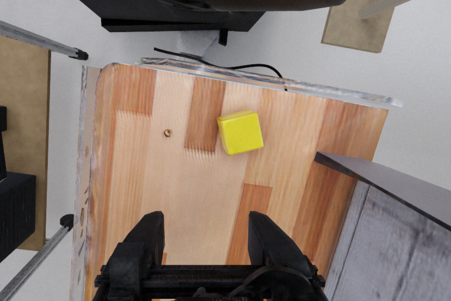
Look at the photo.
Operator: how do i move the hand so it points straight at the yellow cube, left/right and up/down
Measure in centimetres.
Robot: 3.2 right and 4.9 up
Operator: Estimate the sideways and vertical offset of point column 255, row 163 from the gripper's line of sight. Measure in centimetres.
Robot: 4.9 right and 1.8 up
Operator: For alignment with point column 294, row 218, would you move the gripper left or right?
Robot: right
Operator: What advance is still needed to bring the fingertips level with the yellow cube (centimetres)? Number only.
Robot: 4.6
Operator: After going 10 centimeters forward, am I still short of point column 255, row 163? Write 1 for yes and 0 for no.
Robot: 0
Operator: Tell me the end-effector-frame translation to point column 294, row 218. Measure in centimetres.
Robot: 9.0 right, 3.9 down and 7.7 forward
